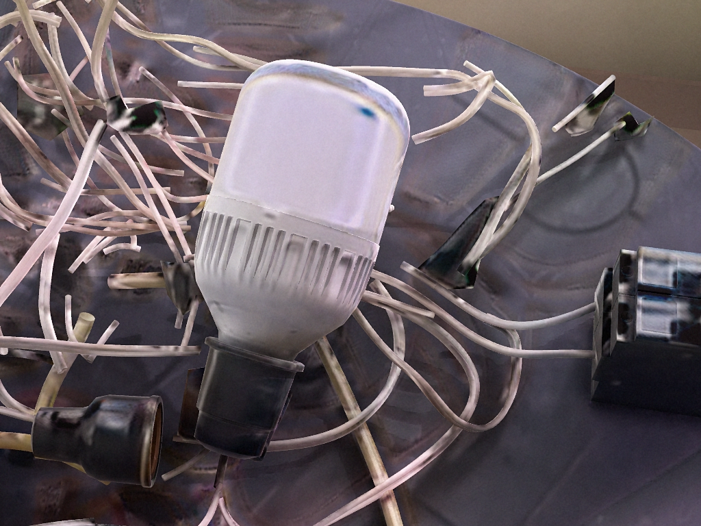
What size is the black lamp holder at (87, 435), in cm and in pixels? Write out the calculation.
Actual size ≈ 6.1 cm
Edges: (32, 426), (161, 442)
Size in the image = √((161 − 32)² + (442 − 426)²) = 130 px
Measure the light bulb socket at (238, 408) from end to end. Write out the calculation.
Actual size ≈ 5.0 cm
Edges: (225, 455), (255, 352)
Size in the image = √((255 − 225)² + (455 − 352)²) = 107 px
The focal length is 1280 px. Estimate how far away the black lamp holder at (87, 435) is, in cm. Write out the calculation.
Distance = focal length × actual size ÷ size in the image = 1280 × 6.1 ÷ 130 = 60.1 cm
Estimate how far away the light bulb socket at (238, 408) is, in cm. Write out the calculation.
Distance = focal length × actual size ÷ size in the image = 1280 × 5.0 ÷ 107 = 59.8 cm
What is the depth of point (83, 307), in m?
0.671
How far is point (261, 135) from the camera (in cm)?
56.1
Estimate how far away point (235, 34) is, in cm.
78.2
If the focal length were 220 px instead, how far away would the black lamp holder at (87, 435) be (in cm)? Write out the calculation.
Distance = focal length × actual size ÷ size in the image = 220 × 6.1 ÷ 130 = 10.3 cm
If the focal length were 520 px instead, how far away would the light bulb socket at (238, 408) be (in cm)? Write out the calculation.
Distance = focal length × actual size ÷ size in the image = 520 × 5.0 ÷ 107 = 24.3 cm
